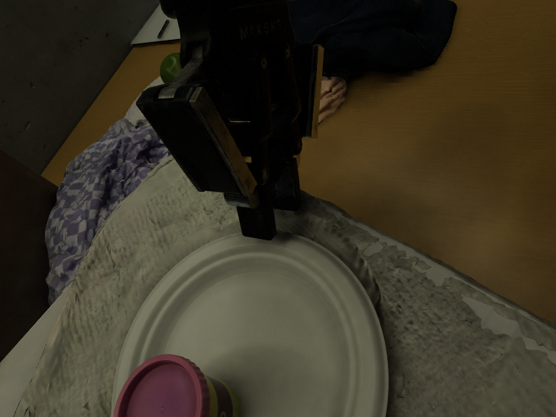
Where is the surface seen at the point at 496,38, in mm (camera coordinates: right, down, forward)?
(283, -219, 489)

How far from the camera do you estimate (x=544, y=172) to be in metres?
0.379

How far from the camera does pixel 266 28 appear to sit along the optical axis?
0.198 metres

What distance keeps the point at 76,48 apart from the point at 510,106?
801mm

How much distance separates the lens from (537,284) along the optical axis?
0.333 metres

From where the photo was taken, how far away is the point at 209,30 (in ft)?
0.537

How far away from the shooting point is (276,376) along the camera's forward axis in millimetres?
224

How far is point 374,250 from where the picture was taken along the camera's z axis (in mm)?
235

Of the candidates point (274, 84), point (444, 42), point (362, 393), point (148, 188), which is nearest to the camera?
point (362, 393)

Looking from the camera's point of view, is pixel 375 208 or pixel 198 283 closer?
pixel 198 283

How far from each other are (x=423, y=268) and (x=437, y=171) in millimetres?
242

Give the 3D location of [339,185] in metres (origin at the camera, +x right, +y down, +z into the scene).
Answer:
(0.076, -0.028, 0.467)

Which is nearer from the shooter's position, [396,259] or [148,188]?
[396,259]

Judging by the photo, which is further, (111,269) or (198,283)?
(111,269)

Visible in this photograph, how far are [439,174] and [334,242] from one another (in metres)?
0.237

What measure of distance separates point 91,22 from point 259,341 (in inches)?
32.96

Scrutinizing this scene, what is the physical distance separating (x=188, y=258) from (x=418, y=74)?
410 millimetres

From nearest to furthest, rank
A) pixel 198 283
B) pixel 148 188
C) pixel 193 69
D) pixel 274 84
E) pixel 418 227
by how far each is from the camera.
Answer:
pixel 193 69, pixel 274 84, pixel 198 283, pixel 148 188, pixel 418 227

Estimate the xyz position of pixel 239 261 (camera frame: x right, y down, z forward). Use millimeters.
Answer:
(-26, 37, 262)

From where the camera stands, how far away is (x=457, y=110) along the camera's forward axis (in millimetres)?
457

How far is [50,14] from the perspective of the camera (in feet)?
2.411

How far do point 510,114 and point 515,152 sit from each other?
0.054 metres

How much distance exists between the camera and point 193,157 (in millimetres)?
177
